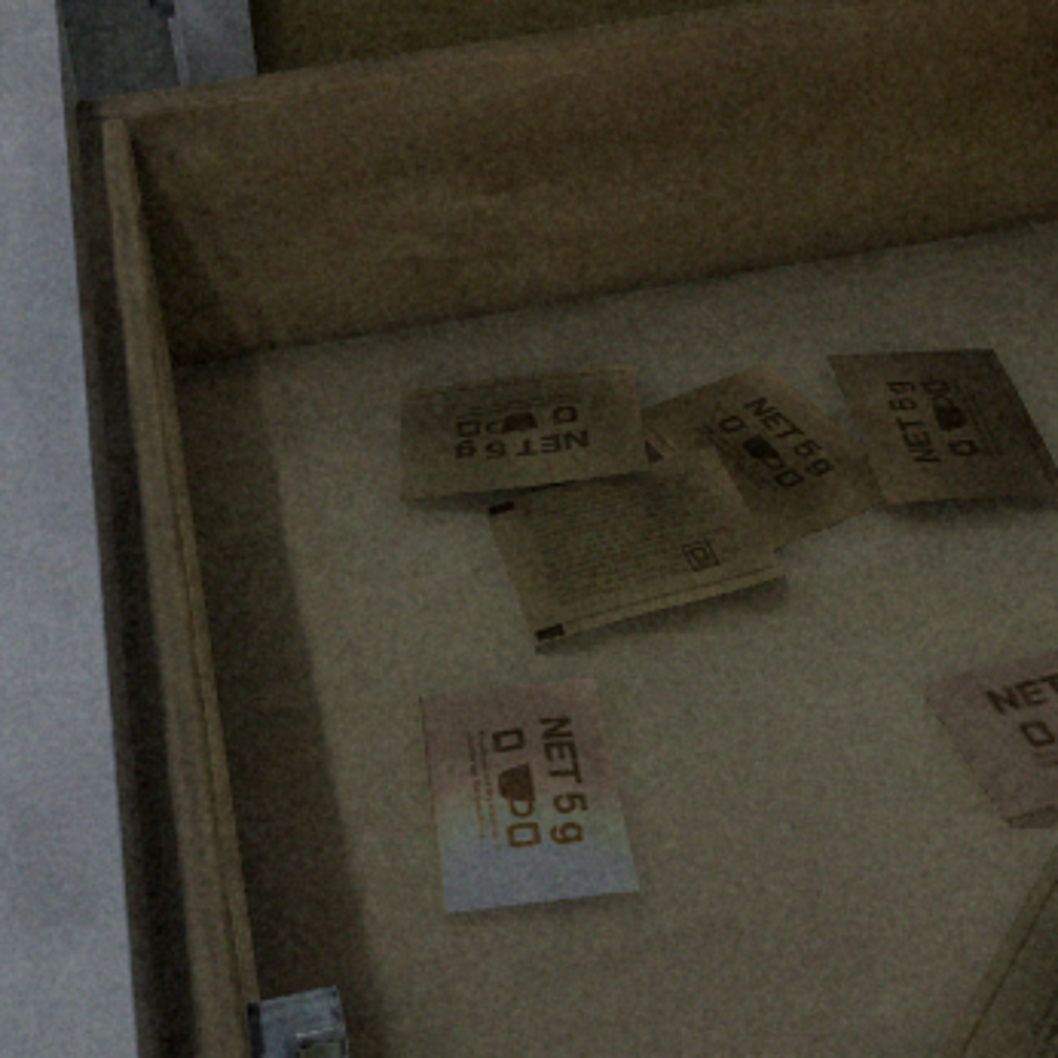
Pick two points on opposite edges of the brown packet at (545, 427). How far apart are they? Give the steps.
Physical size: about 6.3 cm
Opposite edges: (400, 446), (641, 415)
Size in the image = sqrt((641 - 400)^2 + (446 - 415)^2) = 243 px
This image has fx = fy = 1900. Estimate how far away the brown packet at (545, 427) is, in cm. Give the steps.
Distance = focal length * physical size / size in the image = 1900 * 6.3 / 243 = 49.3 cm
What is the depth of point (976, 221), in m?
0.557
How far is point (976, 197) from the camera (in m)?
0.552
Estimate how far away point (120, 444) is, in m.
0.374
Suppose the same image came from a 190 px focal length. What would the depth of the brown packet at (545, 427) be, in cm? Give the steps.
Distance = focal length * physical size / size in the image = 190 * 6.3 / 243 = 4.9 cm
